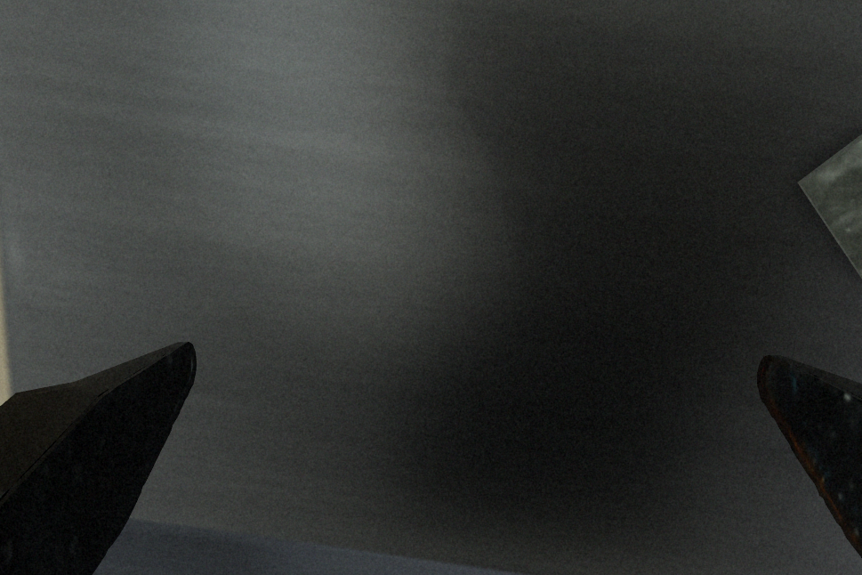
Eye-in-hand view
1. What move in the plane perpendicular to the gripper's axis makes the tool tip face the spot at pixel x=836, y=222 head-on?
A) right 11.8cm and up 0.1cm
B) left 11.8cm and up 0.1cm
A)
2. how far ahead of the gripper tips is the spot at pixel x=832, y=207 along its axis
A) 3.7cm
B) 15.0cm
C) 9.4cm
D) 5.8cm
C)
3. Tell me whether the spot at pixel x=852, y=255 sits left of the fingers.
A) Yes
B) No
B)
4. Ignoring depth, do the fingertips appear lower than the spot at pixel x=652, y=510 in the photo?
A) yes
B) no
B)
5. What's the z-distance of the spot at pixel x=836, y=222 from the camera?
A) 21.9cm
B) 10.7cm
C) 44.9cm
A)
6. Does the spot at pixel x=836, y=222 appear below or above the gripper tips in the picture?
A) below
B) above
B)
